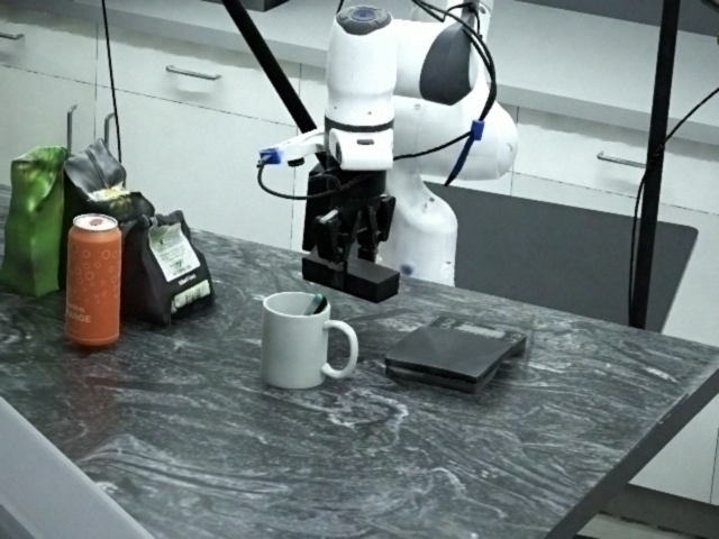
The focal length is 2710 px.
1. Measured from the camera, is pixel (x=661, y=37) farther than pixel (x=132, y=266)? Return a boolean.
True
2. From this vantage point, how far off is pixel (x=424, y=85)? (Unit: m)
~3.41 m.
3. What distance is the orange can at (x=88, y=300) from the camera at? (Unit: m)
~3.32 m.
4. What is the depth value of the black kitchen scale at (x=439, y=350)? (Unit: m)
~3.34 m.
